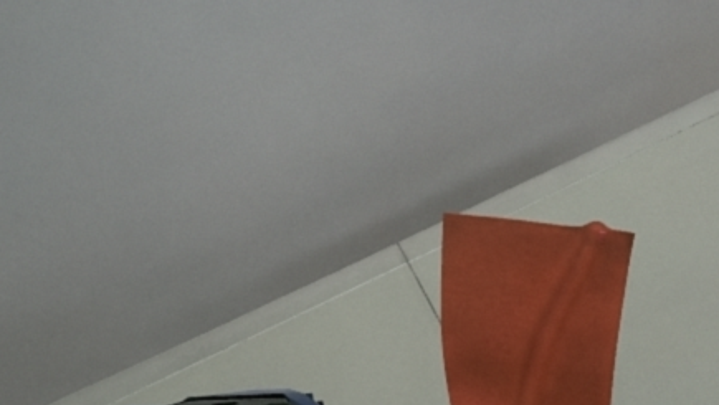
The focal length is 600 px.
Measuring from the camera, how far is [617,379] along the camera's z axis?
0.739 ft

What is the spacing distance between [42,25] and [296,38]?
141 mm

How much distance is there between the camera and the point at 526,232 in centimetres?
6.2

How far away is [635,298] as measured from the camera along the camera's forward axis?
0.25 metres

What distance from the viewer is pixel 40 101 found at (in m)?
0.40

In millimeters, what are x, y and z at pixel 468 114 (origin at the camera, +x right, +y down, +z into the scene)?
(95, -73, 484)

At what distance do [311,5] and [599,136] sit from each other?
0.985 feet

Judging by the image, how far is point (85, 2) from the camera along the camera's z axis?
14.67 inches

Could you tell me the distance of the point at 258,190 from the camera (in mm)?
472

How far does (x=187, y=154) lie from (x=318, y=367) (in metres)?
0.21

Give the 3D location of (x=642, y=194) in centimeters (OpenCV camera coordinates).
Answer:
(15.0, -0.4, 29.1)

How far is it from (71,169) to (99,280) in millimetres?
94

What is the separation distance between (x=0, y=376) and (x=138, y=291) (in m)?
0.11

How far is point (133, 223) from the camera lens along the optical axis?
46.1 cm

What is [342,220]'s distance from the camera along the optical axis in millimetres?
510

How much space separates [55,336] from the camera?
497mm

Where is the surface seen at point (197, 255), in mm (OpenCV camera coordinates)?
(-115, 39, 490)
